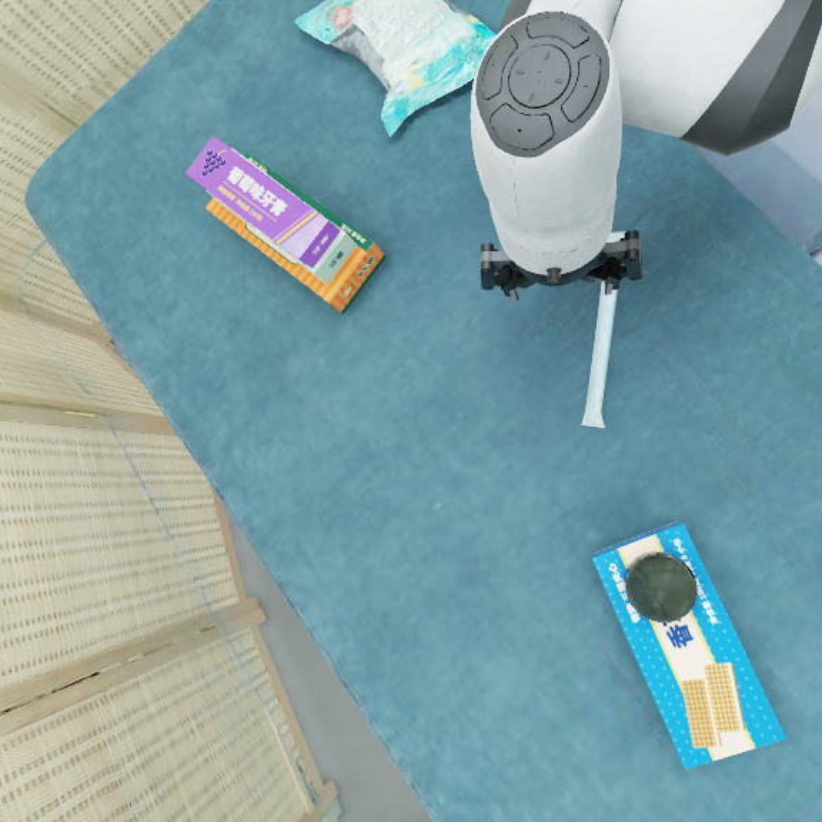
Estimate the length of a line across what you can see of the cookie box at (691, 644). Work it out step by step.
True size ≈ 9.5 cm
Edge pixels: (640, 667), (733, 626)
Size in the image = √((733 − 640)² + (667 − 626)²) = 102 px
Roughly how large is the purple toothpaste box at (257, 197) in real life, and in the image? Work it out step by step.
True size ≈ 18.8 cm
Edge pixels: (199, 154), (326, 249)
Size in the image = √((326 − 199)² + (249 − 154)²) = 159 px
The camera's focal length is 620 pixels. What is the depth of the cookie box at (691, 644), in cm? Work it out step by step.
Distance = focal length × true size / size in the image = 620 × 9.5 / 102 = 57.7 cm
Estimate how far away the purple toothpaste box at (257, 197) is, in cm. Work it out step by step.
Distance = focal length × true size / size in the image = 620 × 18.8 / 159 = 73.3 cm
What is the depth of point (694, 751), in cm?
58.0
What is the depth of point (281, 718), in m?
1.45
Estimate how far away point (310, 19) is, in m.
0.83
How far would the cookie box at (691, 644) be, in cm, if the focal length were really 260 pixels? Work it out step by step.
Distance = focal length × true size / size in the image = 260 × 9.5 / 102 = 24.2 cm
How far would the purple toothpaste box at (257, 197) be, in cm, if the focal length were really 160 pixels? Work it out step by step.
Distance = focal length × true size / size in the image = 160 × 18.8 / 159 = 18.9 cm
